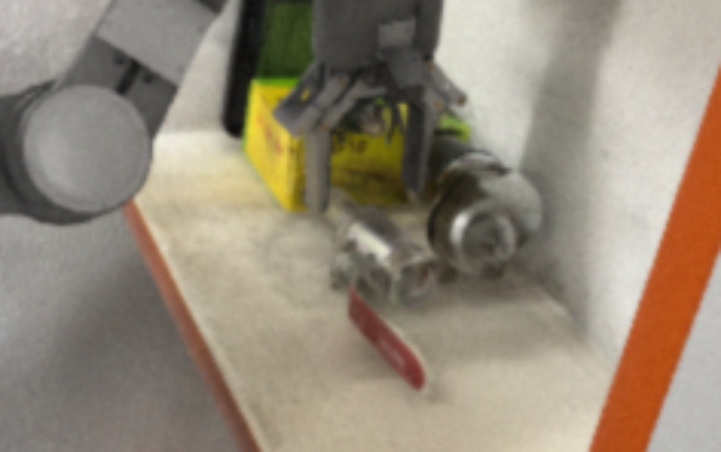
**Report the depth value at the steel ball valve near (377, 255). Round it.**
~92 cm

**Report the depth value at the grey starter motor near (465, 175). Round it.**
~96 cm

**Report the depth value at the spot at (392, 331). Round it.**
~86 cm

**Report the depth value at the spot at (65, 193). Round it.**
~72 cm

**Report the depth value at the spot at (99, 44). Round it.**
~73 cm

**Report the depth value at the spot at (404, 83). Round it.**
~86 cm

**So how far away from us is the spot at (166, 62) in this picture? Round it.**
~74 cm

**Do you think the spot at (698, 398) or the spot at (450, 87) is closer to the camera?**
the spot at (698, 398)

